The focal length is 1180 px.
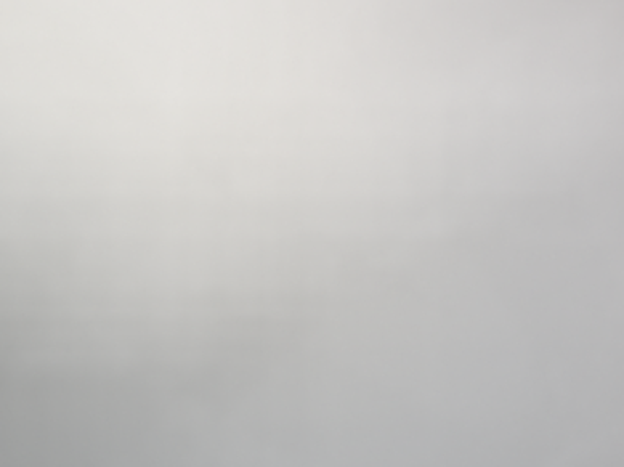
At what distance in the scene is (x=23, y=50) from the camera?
47mm

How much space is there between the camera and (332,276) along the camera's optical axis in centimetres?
4.9

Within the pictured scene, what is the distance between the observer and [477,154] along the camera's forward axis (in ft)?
0.158

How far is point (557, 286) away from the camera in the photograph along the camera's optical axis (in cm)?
4.9

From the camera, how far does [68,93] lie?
0.048m

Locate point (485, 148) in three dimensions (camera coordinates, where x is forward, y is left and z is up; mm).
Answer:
(48, -7, 3)

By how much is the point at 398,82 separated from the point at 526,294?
0.033 feet

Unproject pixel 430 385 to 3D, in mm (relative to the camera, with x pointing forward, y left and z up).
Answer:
(49, -5, -6)

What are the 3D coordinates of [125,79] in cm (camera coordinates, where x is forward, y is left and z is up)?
(4.8, 0.8, 0.6)

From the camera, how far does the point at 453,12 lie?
1.86 inches

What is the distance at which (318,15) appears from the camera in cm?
4.7

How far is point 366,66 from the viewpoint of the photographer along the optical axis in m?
0.048

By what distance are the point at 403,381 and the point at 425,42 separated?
1.4 cm

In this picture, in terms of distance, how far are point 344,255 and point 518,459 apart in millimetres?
11

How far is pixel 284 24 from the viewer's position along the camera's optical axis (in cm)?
4.7
